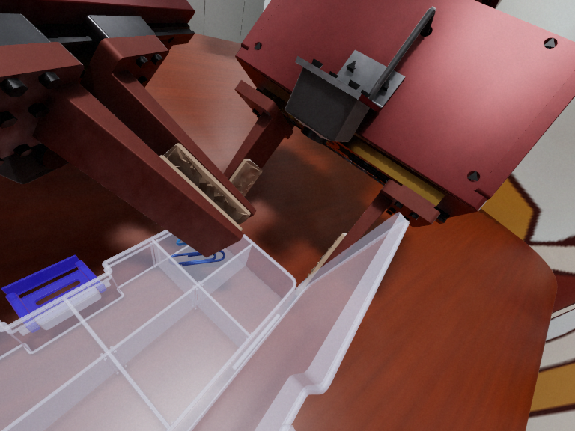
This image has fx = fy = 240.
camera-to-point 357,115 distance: 0.088m
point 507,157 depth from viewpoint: 0.087m
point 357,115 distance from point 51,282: 0.147m
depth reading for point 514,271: 0.217m
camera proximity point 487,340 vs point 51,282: point 51,282
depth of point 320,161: 0.250m
